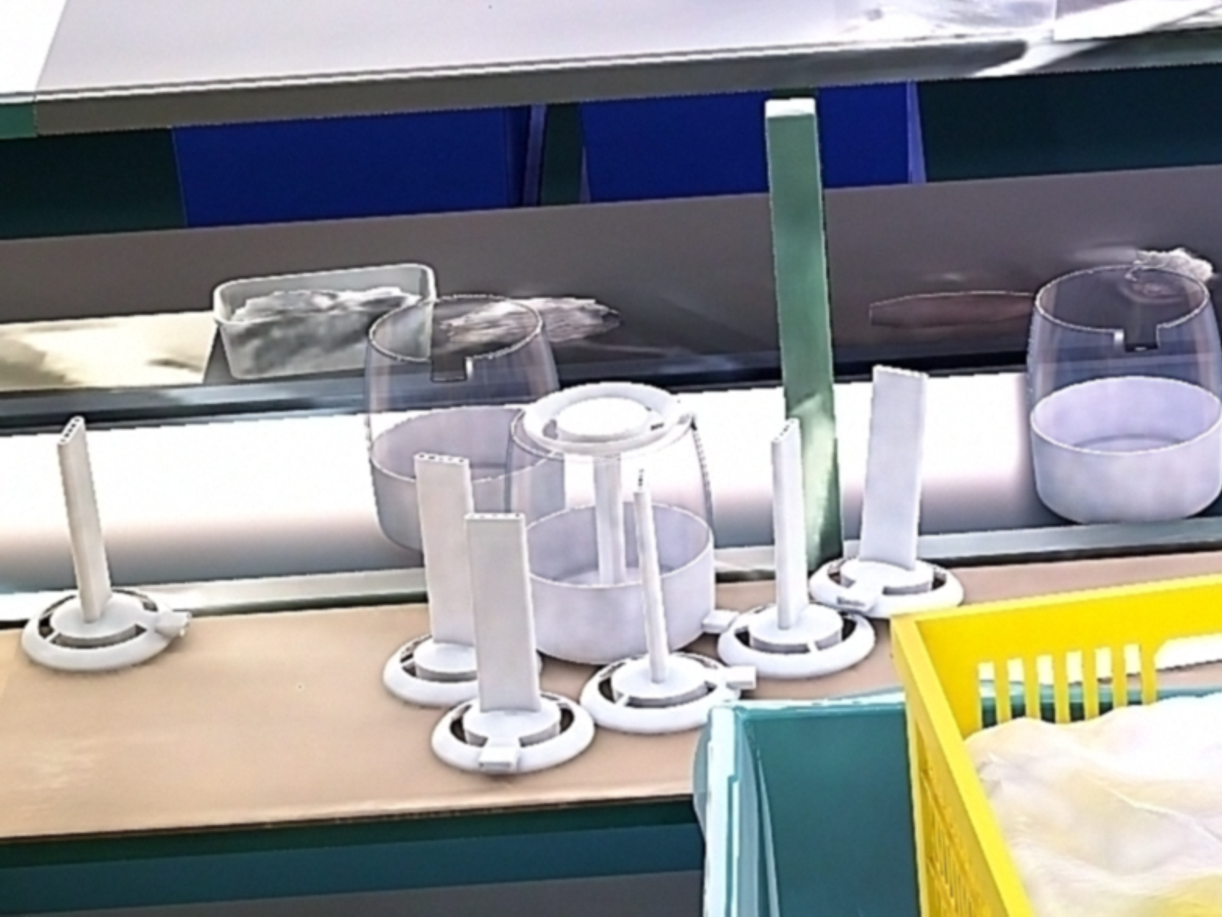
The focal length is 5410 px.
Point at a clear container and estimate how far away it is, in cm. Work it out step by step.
Location: (1091, 410)
Edge pixels: (1118, 266), (1134, 522)
Size in the image = sqrt((1134 - 1118)^2 + (522 - 266)^2) = 256 px
Actual size ≈ 21.6 cm
Distance = focal length * actual size / size in the image = 5410 * 21.6 / 256 = 456.5 cm
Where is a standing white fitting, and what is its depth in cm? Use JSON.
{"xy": [881, 563], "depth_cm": 413.4}
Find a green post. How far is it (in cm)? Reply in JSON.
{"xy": [797, 178], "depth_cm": 406.8}
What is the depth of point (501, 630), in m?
3.929
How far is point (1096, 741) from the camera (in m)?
3.117
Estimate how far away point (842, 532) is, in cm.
418.7
